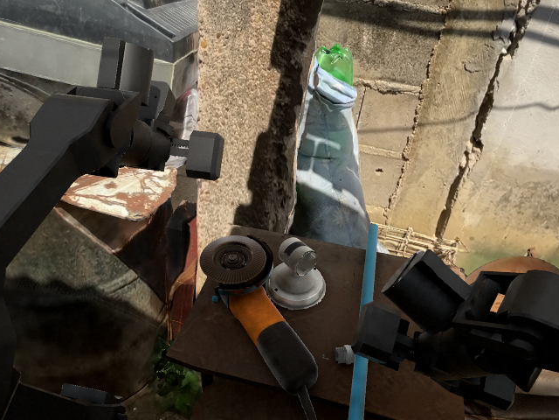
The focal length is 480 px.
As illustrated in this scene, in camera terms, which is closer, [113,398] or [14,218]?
[14,218]

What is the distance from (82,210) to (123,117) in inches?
23.55

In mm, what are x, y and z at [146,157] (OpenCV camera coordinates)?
(-160, -62, 571)

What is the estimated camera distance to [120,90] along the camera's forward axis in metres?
0.502

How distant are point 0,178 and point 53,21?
0.565 m

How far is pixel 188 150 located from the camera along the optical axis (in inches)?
24.24

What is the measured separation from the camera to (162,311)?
1.473 metres

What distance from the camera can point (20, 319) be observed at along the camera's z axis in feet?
3.815

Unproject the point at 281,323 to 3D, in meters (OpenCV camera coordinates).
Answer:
(0.003, 0.178, 0.748)

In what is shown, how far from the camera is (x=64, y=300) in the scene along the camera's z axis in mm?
1130

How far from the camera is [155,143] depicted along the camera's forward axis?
57.9 centimetres

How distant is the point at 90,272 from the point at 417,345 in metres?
0.841

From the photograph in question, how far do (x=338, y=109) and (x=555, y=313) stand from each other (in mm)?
856

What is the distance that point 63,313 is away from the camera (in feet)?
3.809

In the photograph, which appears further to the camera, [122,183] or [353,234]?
[353,234]

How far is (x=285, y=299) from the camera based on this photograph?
845mm

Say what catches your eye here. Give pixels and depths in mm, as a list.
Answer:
- long blue pipe [362,376]: 692 mm
- white lamp holder [306,283]: 857 mm
- green plastic bottle [339,65]: 1096 mm

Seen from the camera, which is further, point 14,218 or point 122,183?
point 122,183
